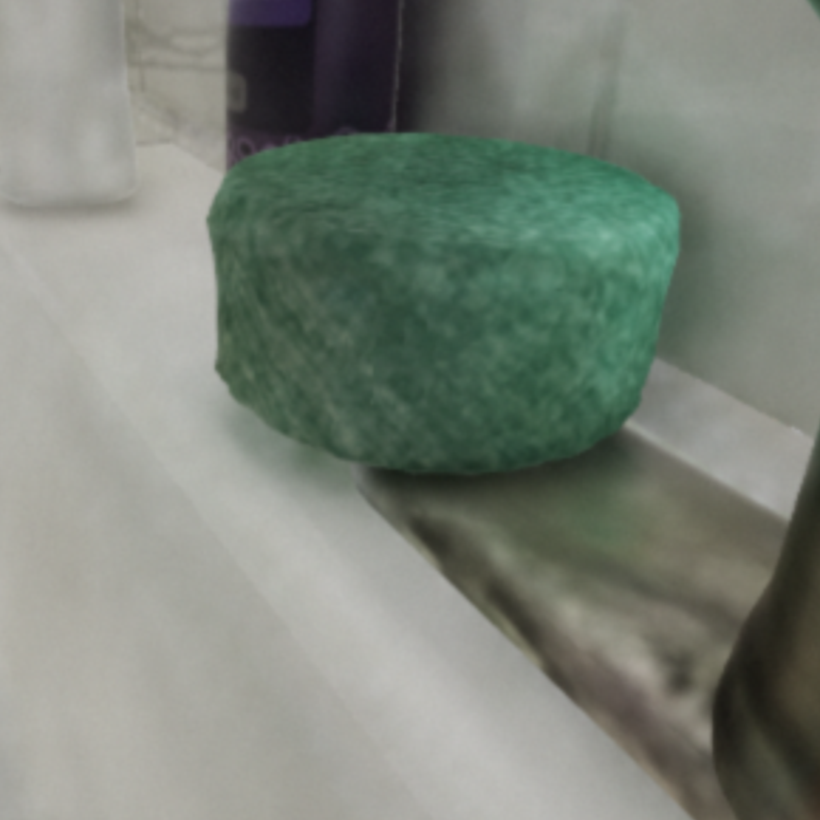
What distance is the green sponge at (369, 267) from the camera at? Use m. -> From the lens, the green sponge at (369, 267) is about 0.155 m away.
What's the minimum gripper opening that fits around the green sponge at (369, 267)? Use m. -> The true width of the green sponge at (369, 267) is 0.088 m.
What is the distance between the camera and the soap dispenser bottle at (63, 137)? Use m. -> Measured from the camera, the soap dispenser bottle at (63, 137) is 0.327 m away.
